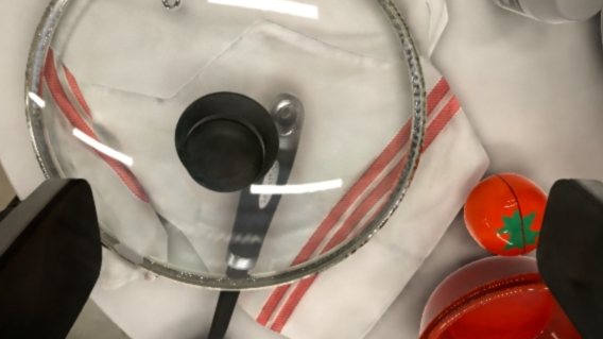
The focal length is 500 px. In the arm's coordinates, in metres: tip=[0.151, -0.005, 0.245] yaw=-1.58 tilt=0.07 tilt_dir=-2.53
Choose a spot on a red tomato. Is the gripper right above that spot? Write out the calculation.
Red tomato: at (496, 224)
Where the gripper would land: (290, 8)
Error right in the picture ≈ 0.139 m
Error up in the picture ≈ -0.146 m
Picture right, in the arm's axes = (cos(yaw), sin(yaw)) = (cos(-1.58), sin(-1.58)) = (-0.009, -1.000)
Picture up, in the arm's axes = (-sin(yaw), cos(yaw)) = (1.000, -0.009)
Move = error right × picture right + error up × picture up = 0.139 × (-0.009, -1.000) + (-0.146) × (1.000, -0.009) = (-0.147, -0.138) m
Target = tip + move = (0.151, -0.005) + (-0.147, -0.138) = (0.004, -0.143) m
Length of the move = √((-0.147)² + (-0.138)²) = 0.202 m
Lined up (within 0.02 m)? 0.202 ≥ 0.02, so no
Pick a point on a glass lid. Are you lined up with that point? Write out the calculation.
Glass lid: at (221, 88)
Where the gripper would land: (290, 8)
Error right in the picture ≈ -0.040 m
Error up in the picture ≈ -0.041 m
Picture right, in the arm's axes = (cos(yaw), sin(yaw)) = (cos(-1.58), sin(-1.58)) = (-0.009, -1.000)
Picture up, in the arm's axes = (-sin(yaw), cos(yaw)) = (1.000, -0.009)
Move = error right × picture right + error up × picture up = -0.040 × (-0.009, -1.000) + (-0.041) × (1.000, -0.009) = (-0.041, 0.040) m
Target = tip + move = (0.151, -0.005) + (-0.041, 0.040) = (0.110, 0.035) m
Length of the move = √((-0.041)² + 0.040²) = 0.057 m
Lined up (within 0.02 m)? 0.057 ≥ 0.02, so no
